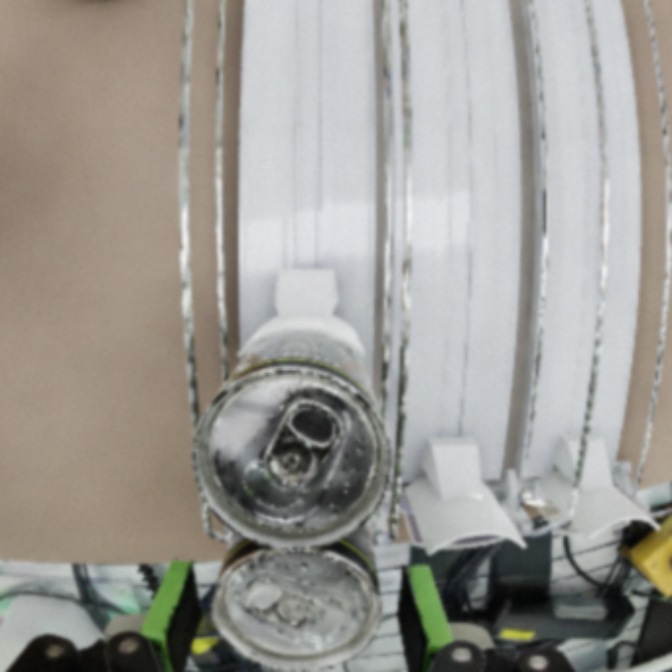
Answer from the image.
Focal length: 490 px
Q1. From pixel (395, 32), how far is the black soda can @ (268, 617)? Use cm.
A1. About 25.4 cm.

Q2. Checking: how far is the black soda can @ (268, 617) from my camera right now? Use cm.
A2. About 13.2 cm.

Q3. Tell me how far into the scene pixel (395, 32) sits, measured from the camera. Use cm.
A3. About 20.9 cm.

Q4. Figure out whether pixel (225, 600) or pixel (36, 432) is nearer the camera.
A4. Pixel (225, 600).

